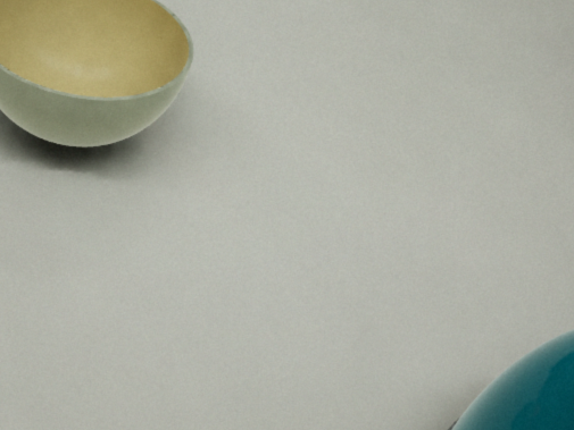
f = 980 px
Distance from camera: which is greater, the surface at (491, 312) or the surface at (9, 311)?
the surface at (491, 312)
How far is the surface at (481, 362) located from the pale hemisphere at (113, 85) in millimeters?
173 millimeters
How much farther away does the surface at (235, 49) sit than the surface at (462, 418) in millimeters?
151 millimeters
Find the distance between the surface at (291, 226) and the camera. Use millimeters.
360 millimeters
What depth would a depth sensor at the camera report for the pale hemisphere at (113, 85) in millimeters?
379 millimeters
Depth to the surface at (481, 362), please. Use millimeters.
335 millimeters
